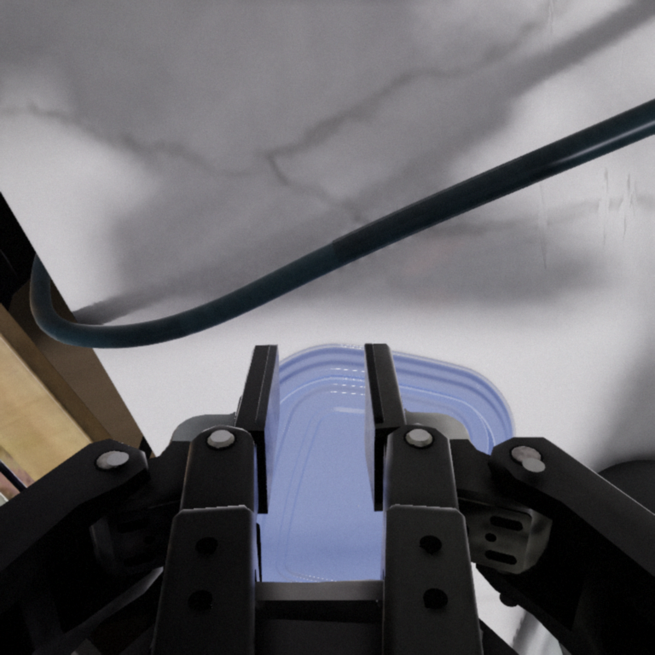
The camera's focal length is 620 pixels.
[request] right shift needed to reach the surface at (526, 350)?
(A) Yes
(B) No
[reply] (A) Yes
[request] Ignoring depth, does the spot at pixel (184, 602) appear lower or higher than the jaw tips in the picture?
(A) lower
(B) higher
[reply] (A) lower
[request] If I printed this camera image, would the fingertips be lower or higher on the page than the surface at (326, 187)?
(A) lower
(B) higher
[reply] (A) lower
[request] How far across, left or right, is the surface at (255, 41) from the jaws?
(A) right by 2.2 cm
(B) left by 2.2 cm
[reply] (B) left by 2.2 cm
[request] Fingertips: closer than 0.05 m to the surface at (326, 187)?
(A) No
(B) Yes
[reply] (A) No
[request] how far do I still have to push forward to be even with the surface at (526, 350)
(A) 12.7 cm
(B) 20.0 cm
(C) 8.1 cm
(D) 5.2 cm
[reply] (C) 8.1 cm
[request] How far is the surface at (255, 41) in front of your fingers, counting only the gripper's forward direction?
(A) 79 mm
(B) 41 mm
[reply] (A) 79 mm
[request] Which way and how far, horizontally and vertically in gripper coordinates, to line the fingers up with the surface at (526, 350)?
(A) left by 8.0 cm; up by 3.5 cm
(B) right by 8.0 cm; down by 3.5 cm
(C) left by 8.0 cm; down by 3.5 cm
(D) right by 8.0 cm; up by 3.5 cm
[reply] (B) right by 8.0 cm; down by 3.5 cm
